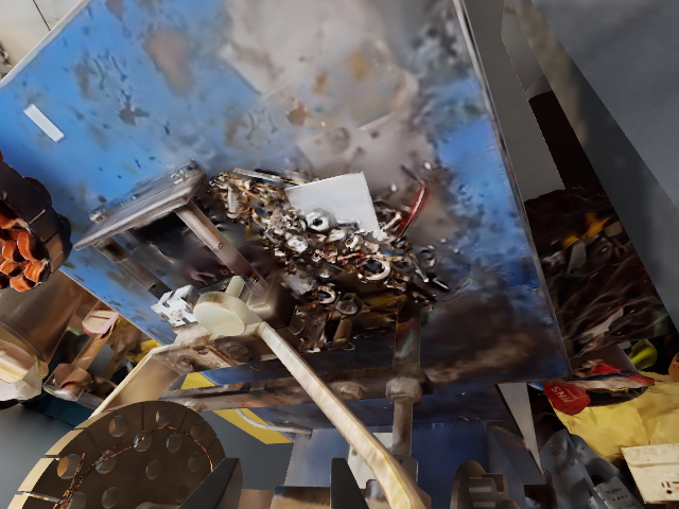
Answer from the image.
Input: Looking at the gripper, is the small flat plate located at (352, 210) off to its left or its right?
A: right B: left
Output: A
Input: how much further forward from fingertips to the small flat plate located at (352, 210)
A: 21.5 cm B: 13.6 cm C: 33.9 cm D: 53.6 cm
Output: B
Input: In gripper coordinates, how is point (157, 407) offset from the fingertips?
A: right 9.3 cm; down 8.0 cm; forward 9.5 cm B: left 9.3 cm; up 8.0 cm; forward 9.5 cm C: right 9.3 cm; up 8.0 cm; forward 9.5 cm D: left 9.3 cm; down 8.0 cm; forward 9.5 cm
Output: D
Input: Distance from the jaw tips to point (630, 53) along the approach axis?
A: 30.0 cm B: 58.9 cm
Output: A
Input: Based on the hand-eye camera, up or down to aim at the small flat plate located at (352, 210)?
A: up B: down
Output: A
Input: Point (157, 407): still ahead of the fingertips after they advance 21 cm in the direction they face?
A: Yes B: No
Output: B
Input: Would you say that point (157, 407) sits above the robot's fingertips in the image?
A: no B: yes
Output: B
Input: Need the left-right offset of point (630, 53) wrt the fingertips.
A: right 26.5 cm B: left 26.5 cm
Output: A
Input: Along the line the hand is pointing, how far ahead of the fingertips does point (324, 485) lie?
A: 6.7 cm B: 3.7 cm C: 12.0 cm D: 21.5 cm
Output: D
